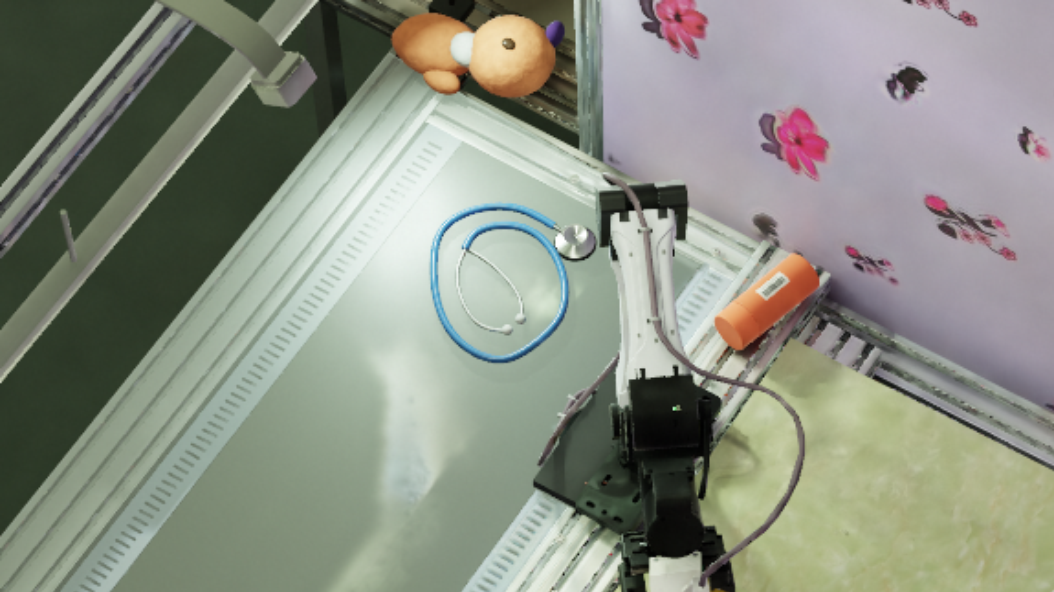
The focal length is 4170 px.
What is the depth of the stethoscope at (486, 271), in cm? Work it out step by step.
Real span ≈ 17.3 cm
Opposite edges: (431, 246), (566, 308)
Span in pixels = √((566 - 431)² + (308 - 246)²) = 149 px
Depth = focal length · real span / span in pixels = 4170 · 17.3 / 149 = 484.2 cm
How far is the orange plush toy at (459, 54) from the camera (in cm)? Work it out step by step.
Real span ≈ 18.4 cm
Opposite edges: (398, 53), (555, 57)
Span in pixels = √((555 - 398)² + (57 - 53)²) = 157 px
Depth = focal length · real span / span in pixels = 4170 · 18.4 / 157 = 488.7 cm
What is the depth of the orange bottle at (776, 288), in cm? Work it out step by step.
Real span ≈ 4.9 cm
Opposite edges: (765, 275), (793, 309)
Span in pixels = √((793 - 765)² + (309 - 275)²) = 44 px
Depth = focal length · real span / span in pixels = 4170 · 4.9 / 44 = 464.4 cm
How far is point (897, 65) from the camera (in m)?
4.290
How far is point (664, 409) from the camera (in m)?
4.125
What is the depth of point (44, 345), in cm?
557.5
